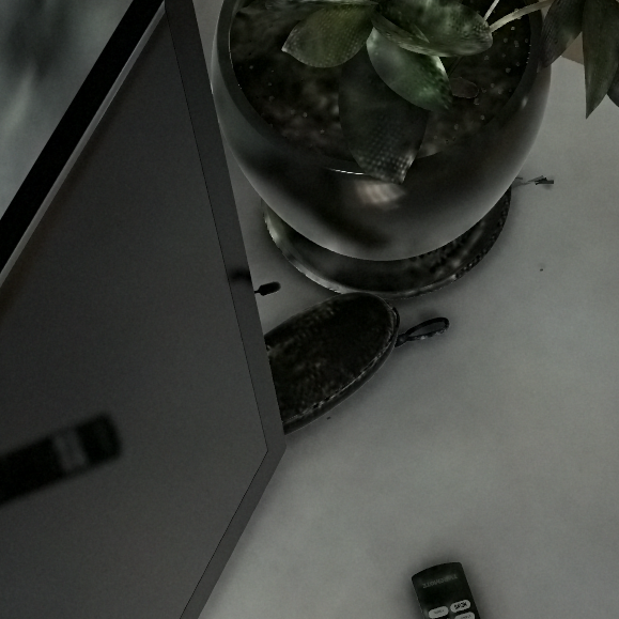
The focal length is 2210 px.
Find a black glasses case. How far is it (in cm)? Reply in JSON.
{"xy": [338, 354], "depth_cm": 157.4}
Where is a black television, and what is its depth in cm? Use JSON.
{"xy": [48, 463], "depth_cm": 113.1}
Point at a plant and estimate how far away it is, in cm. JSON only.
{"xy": [347, 21], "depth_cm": 131.7}
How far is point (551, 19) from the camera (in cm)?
135.7
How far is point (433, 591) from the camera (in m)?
1.529
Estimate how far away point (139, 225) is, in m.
1.124
